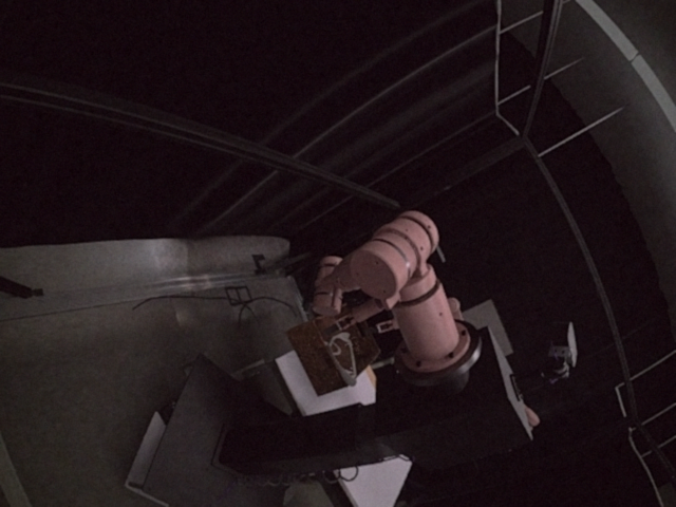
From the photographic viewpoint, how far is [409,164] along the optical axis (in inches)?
87.10

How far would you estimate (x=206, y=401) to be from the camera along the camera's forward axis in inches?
39.59

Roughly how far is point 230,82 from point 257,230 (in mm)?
1451

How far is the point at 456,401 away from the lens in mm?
527

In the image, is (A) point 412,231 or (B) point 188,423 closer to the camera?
(A) point 412,231

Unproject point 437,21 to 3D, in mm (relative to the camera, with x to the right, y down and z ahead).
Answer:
(346, -803, 881)

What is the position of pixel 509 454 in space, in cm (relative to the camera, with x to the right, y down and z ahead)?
(133.2, 156.1, 191.8)

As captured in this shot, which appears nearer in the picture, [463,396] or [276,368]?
[463,396]

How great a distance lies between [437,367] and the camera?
49.5 centimetres

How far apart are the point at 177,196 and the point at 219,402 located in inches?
34.11

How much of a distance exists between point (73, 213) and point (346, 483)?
1.38m

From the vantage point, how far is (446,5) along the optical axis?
795 millimetres

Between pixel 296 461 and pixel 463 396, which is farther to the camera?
pixel 296 461

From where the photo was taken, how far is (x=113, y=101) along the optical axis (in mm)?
417

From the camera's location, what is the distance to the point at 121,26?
444 mm

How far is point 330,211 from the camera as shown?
2.50 metres

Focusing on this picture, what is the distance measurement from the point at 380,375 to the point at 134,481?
92.1 centimetres
